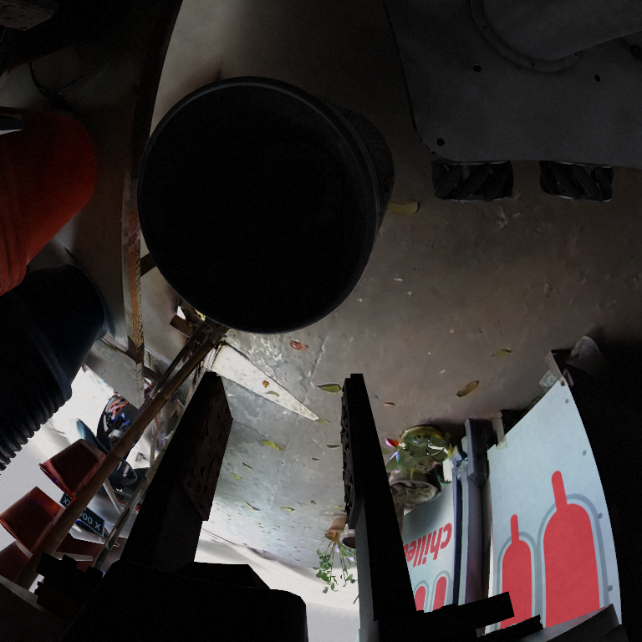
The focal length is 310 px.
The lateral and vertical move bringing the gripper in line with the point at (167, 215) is 19.5 centimetres left and 1.4 centimetres up.
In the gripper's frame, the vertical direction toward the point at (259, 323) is down.
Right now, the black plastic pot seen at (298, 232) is 42.7 centimetres from the gripper tips.
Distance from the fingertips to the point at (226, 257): 38.1 centimetres.
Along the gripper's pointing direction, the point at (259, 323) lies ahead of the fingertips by 25.0 centimetres.
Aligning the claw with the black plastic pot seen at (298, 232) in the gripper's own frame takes 2.4 centimetres left and 4.9 centimetres down.
